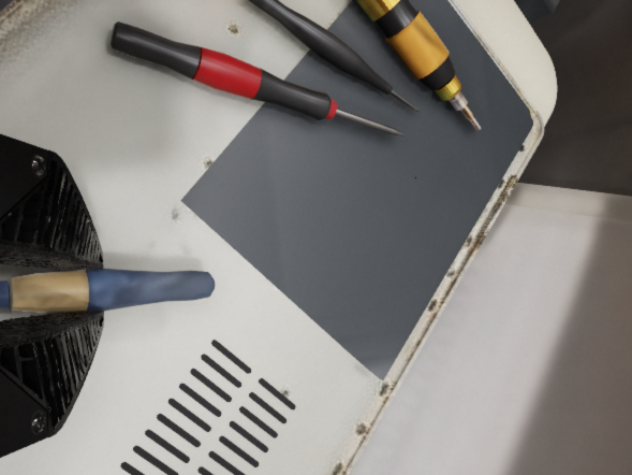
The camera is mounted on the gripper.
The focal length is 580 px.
What distance is the gold screwdriver handle at (427, 55) from the camera at?
Options: 11.1 inches | 22.5 inches
11.1 inches
How much should the hand move in the plane at right angles to the fingers to point right at the gold screwdriver handle at (427, 55)?
Options: 4.7 inches left, then 4.4 inches down | 4.7 inches left, then 4.4 inches up | 4.7 inches right, then 4.4 inches down | 4.7 inches right, then 4.4 inches up
4.7 inches right, then 4.4 inches up
